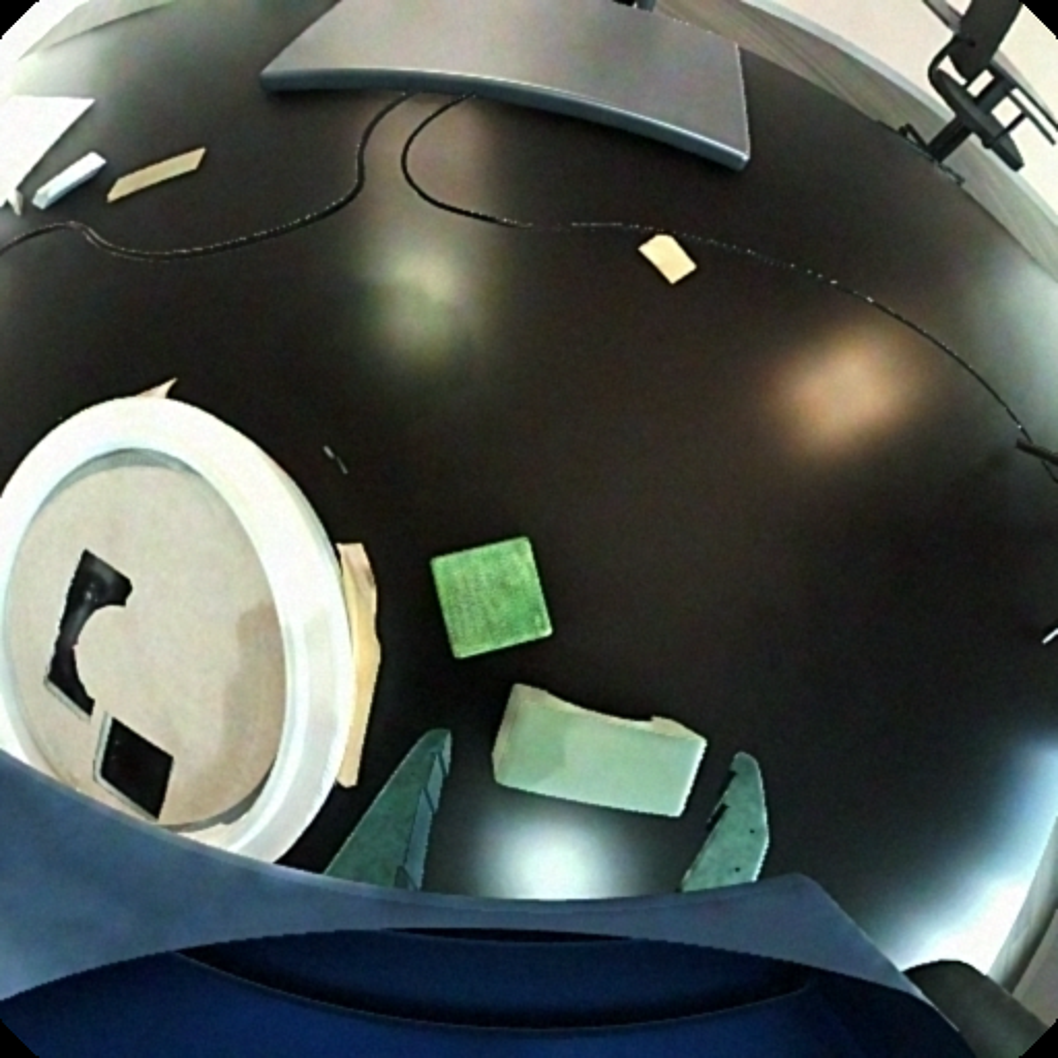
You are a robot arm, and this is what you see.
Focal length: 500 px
(1) For a 7 cm opening, is the green block located at (496, 579) narrow enough?
[A] Yes
[B] No
Solution: [A]
(2) Of the two, the laptop located at (707, 116) and the pale block located at (552, 744), which is closest to the camera?
[A] the pale block
[B] the laptop
Solution: [A]
(3) From where this photo was taken, how far away is the green block located at (496, 579)?
[A] 3.1 cm
[B] 13.9 cm
[C] 6.6 cm
Solution: [B]
